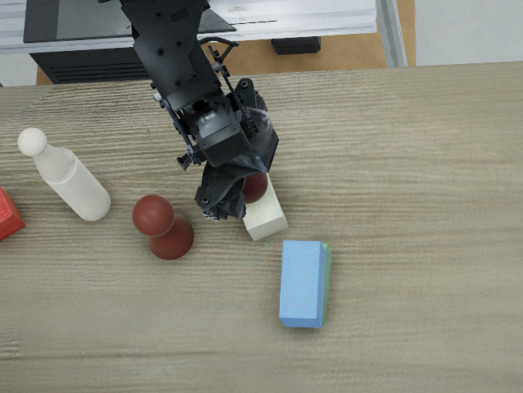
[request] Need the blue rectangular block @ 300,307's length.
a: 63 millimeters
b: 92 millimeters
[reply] a: 63 millimeters
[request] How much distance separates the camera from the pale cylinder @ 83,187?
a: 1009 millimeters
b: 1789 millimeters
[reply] a: 1009 millimeters
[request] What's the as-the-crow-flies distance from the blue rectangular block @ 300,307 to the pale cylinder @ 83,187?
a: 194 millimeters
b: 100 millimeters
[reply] a: 194 millimeters
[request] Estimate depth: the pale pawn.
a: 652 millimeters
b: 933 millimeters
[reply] b: 933 millimeters
